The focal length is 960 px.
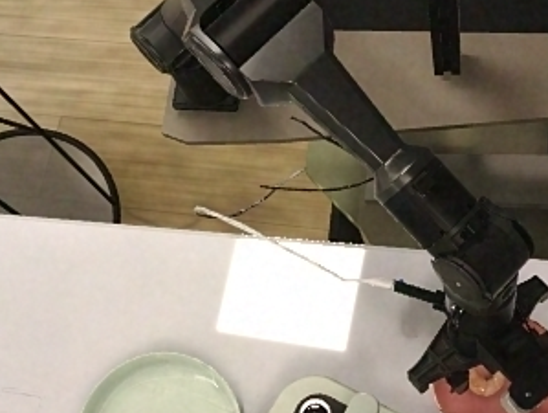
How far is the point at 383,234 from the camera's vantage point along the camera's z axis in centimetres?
150.1

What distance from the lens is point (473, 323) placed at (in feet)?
2.604

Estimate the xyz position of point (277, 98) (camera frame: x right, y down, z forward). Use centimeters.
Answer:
(0.3, -8.4, 76.1)

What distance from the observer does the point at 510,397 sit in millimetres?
797

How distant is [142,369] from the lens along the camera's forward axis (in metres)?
1.042

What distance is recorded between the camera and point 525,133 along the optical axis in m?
1.516

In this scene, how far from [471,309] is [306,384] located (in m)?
0.240

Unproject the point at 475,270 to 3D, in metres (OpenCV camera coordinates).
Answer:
(0.153, 0.049, 0.723)

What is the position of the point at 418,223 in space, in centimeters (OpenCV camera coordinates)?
(11.1, 1.3, 73.4)

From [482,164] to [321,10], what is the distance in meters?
0.796

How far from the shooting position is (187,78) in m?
1.080

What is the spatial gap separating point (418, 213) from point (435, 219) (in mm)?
13

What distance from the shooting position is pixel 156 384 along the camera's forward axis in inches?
40.70

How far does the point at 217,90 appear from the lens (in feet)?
3.664

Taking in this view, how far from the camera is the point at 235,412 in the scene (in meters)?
0.998
